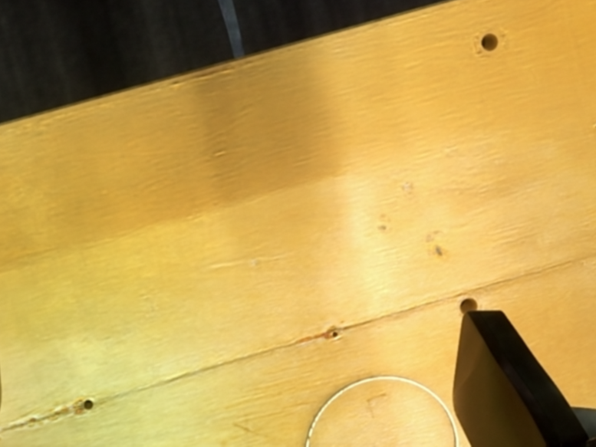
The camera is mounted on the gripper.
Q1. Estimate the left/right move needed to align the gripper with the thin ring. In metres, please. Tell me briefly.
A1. Maybe 0.079 m right.

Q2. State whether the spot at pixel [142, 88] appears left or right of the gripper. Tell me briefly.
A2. Hmm, left.

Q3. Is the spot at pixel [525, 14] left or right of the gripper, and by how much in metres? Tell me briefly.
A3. From here, 0.162 m right.

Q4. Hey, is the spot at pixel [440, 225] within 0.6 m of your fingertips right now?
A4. Yep

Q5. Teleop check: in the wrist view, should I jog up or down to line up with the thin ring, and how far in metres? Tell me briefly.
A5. A correction of 0.177 m down.

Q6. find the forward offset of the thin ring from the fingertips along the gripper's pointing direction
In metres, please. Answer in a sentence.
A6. I'd say 0.222 m.

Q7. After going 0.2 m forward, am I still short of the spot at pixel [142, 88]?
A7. Yep

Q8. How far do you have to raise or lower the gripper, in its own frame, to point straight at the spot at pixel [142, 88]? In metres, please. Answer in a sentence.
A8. The gripper should go 0.033 m down.

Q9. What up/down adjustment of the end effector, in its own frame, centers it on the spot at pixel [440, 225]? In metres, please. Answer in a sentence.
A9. Go 0.102 m down.

